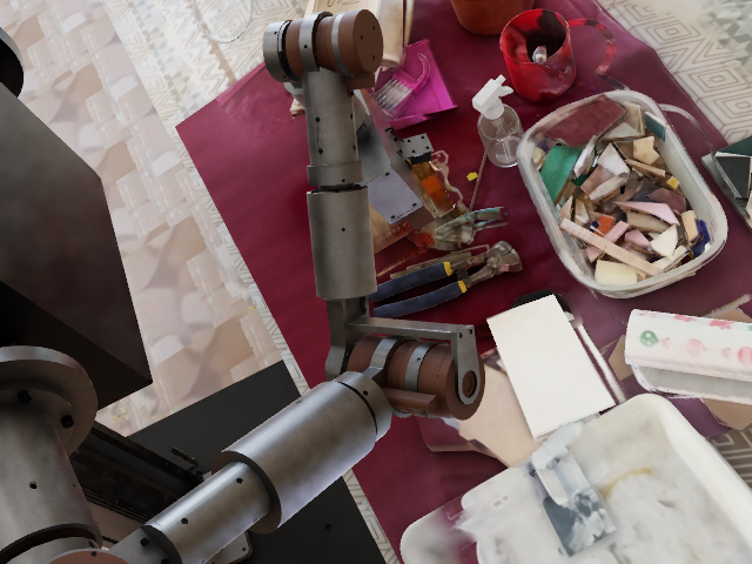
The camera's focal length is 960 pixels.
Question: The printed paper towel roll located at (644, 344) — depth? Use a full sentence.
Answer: In camera coordinates, the printed paper towel roll located at (644, 344) has a depth of 1.12 metres.

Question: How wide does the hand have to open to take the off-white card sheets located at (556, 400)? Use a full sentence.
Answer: To fit around the off-white card sheets located at (556, 400), the fingers should spread 0.09 metres.

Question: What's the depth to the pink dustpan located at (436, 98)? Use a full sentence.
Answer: The pink dustpan located at (436, 98) appears at a camera distance of 1.44 metres.

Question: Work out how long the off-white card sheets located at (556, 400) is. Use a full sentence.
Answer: The longest side of the off-white card sheets located at (556, 400) is approximately 0.16 metres.

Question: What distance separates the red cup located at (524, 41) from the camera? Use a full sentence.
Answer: Along the camera's viewing axis, the red cup located at (524, 41) is 1.39 metres out.

